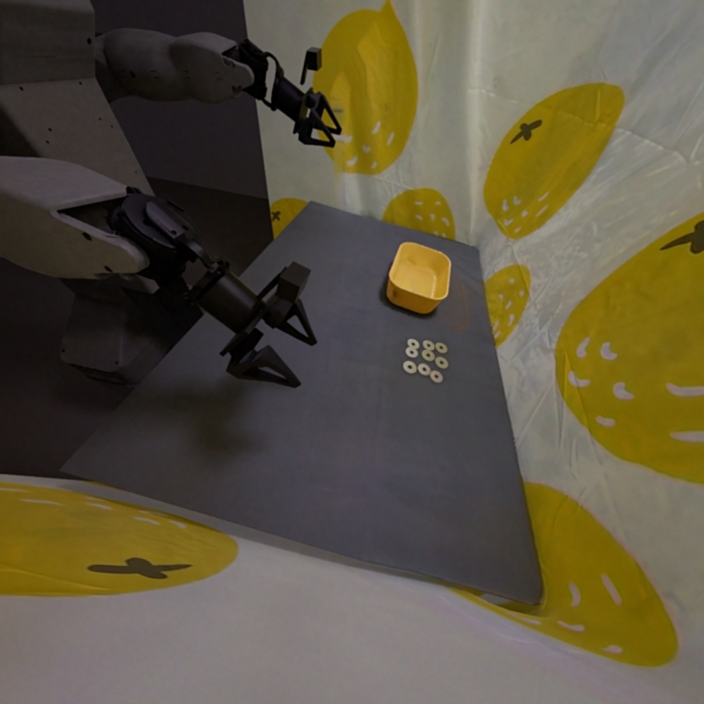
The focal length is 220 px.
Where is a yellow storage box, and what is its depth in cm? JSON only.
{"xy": [427, 289], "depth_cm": 67.7}
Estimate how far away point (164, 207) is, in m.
0.21
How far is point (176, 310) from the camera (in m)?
0.74
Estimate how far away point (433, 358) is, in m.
0.52
